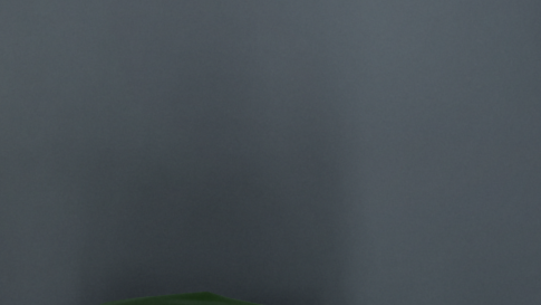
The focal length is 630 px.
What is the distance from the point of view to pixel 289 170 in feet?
0.380

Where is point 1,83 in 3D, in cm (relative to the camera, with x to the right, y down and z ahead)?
(-4.6, -1.2, 11.0)

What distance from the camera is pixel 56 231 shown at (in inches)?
4.64

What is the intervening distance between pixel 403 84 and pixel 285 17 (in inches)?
0.95

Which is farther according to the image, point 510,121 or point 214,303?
point 510,121

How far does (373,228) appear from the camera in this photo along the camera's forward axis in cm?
12.0

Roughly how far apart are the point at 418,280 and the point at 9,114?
3.21 inches

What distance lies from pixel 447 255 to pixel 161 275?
2.16 inches

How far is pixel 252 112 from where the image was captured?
0.369 ft

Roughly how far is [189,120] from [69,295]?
1.62 inches

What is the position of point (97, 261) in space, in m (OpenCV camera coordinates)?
(-0.032, 0.020, 0.120)

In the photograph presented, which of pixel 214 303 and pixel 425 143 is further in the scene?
pixel 425 143

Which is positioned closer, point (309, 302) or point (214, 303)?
point (214, 303)

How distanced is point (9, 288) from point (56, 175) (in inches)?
0.96

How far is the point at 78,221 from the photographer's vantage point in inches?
4.63

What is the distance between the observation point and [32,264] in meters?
0.120

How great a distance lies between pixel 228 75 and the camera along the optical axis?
11.1 centimetres

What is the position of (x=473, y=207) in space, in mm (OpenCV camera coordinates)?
(38, 10, 119)

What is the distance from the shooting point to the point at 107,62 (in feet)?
0.359

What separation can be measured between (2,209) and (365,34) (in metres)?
0.072

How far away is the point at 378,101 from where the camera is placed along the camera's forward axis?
0.113 meters
